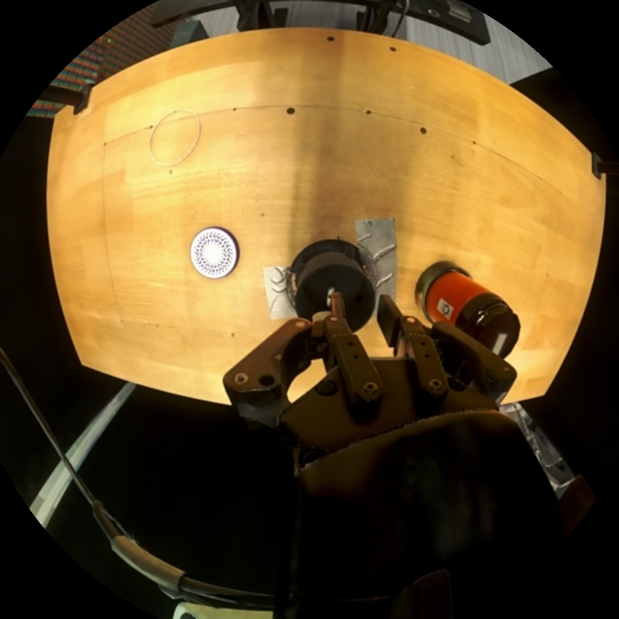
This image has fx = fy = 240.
- What forward distance along the tool axis separates the fingertips from the point at 403,162? Round it.
- 13 cm
- If I'm looking through this camera, how far away is the point at 204,88? Round it.
- 19 cm
- Looking at the image, is the point at 204,88 situated on the gripper's left or right?
- left
- Is the separation between the point at 244,94 and the tool tip below 50 cm? (yes/no)
- yes
- how much to move the arm left or right and up or down so it lines up with the point at 403,162
Round it.
- right 7 cm, up 13 cm
